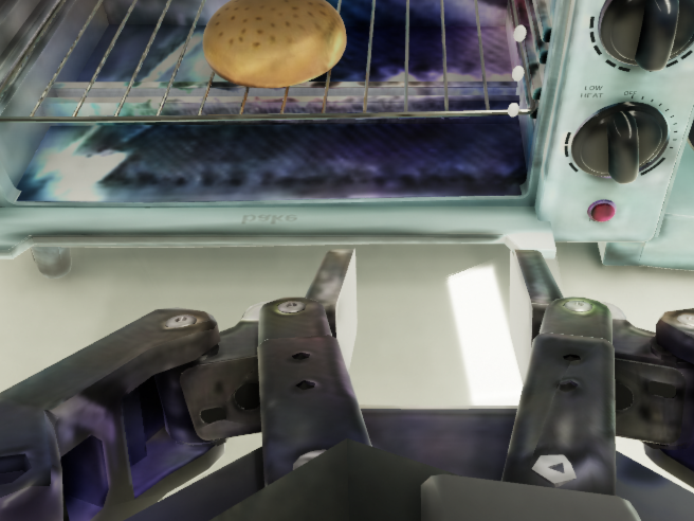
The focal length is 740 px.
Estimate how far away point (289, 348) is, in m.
0.106
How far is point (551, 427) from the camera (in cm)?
8.6
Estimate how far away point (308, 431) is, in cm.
8.5
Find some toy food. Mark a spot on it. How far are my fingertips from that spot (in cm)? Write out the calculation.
Where the fingertips would meet: pixel (431, 286), depth ≈ 18.1 cm
Toy food: pixel (291, 31), depth ≈ 32.6 cm
Ahead = object depth - fingertip depth = 32.6 - 18.1 = 14.5 cm
Right of the fingertips ≈ -6.0 cm
Down from the fingertips ≈ -9.9 cm
Straight-line distance = √(ahead² + right² + down²) = √(14.5² + (-6.0)² + (-9.9)²) = 18.6 cm
